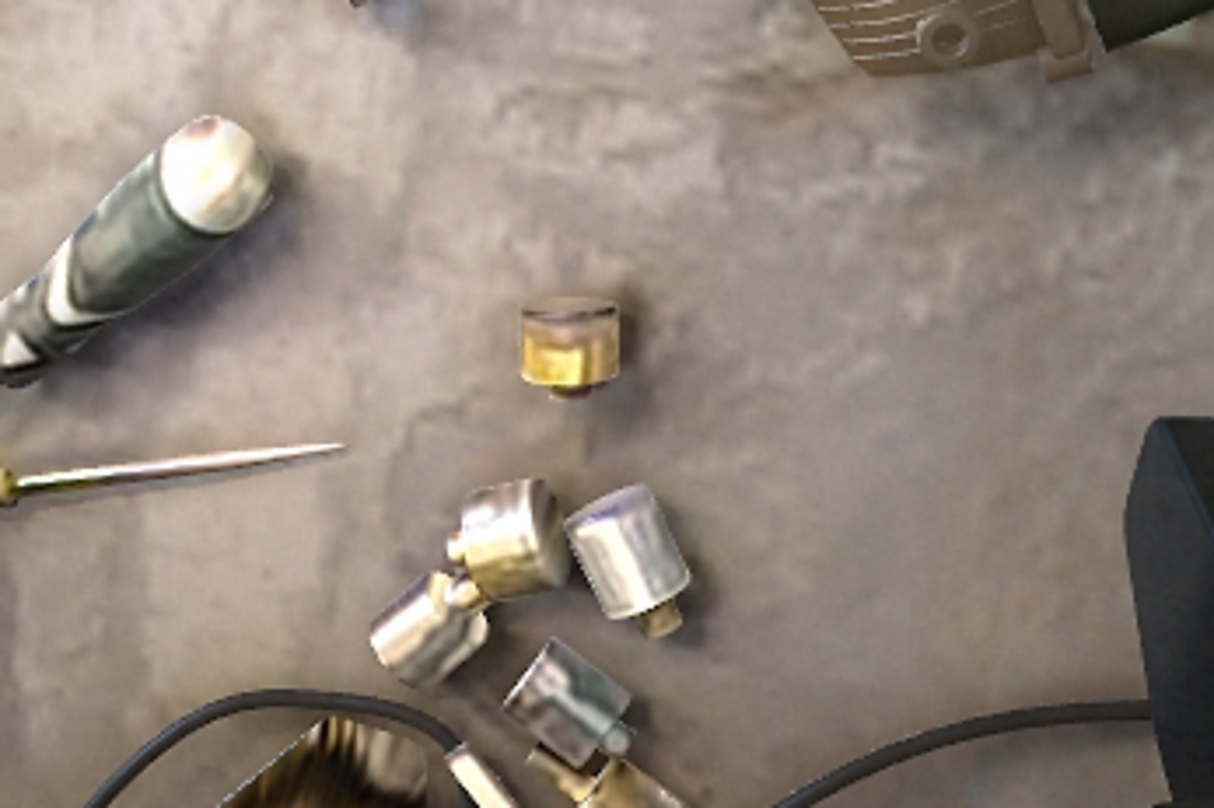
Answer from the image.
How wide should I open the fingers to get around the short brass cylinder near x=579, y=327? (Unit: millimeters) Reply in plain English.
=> Maybe 26 mm.
